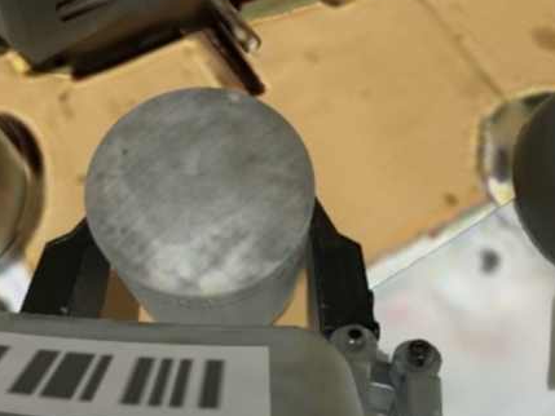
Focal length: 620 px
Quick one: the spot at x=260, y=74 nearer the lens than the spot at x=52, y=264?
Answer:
No
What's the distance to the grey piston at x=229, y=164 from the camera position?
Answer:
Approx. 13.8 cm
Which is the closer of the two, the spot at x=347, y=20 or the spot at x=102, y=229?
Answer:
The spot at x=102, y=229
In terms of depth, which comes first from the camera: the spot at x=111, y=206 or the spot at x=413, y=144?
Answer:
The spot at x=111, y=206
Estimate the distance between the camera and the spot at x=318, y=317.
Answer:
Approx. 12.9 cm
